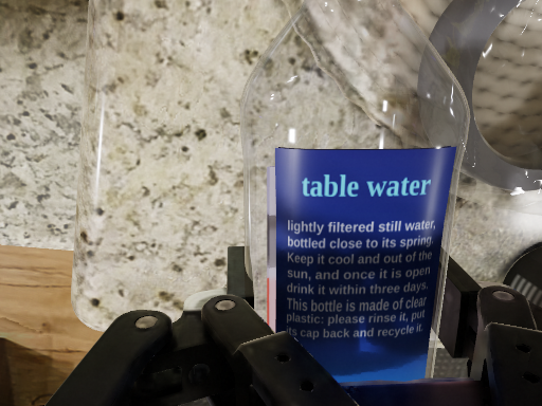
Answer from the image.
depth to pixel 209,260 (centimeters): 28.6
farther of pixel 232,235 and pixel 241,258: pixel 232,235
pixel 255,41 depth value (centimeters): 25.1
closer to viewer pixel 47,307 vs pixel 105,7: pixel 105,7
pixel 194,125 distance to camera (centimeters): 25.9
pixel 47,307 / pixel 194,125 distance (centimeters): 123.7
